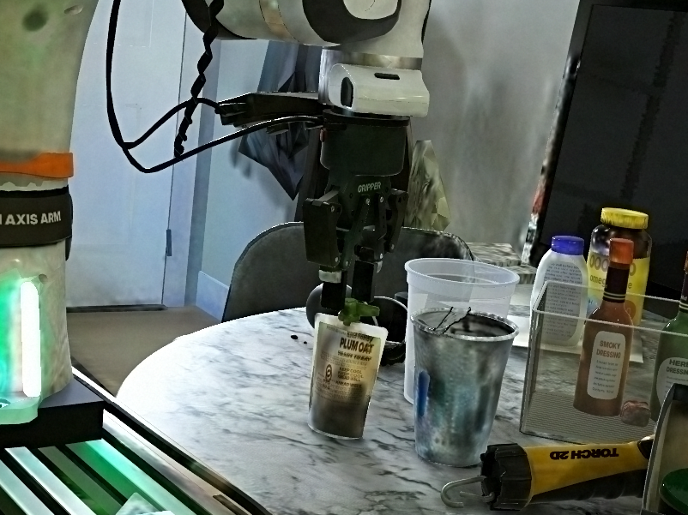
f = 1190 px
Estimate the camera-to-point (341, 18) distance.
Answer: Approximately 0.924 metres.
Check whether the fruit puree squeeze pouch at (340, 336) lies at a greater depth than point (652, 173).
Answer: no
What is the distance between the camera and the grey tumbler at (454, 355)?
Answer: Depth: 1.028 metres.
